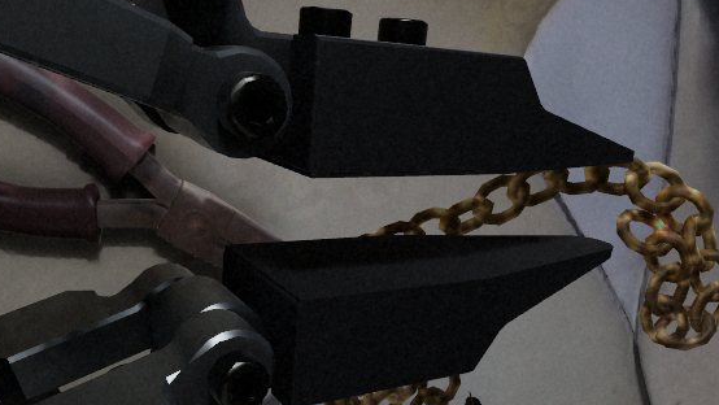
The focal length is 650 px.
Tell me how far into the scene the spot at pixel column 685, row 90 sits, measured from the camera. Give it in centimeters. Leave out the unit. 22
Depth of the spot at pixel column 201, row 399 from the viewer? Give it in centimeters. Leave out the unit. 6
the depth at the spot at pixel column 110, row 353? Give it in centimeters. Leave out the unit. 7
